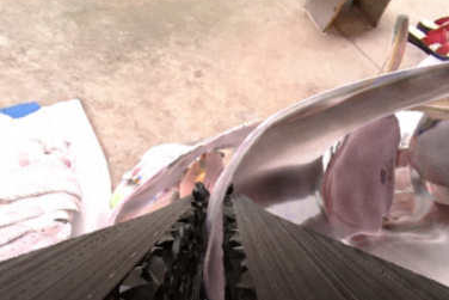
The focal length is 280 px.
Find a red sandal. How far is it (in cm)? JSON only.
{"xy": [436, 43], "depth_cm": 120.1}
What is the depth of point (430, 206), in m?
0.209
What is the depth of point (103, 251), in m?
0.031
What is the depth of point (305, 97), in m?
0.939
